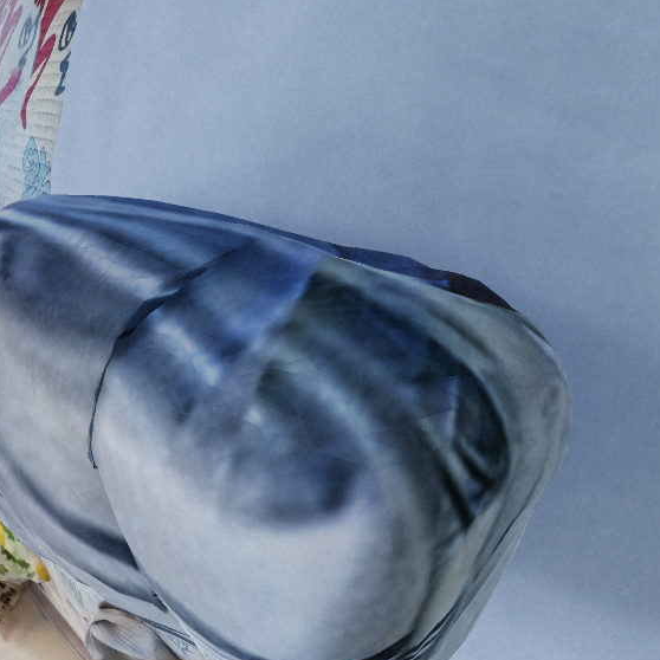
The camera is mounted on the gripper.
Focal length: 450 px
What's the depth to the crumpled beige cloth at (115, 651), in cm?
52.6
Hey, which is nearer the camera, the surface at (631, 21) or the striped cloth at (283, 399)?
striped cloth at (283, 399)
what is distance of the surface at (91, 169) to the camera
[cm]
29.1
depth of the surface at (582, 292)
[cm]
14.2
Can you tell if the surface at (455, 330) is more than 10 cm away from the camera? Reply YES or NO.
NO
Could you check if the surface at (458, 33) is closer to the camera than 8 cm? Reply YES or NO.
NO
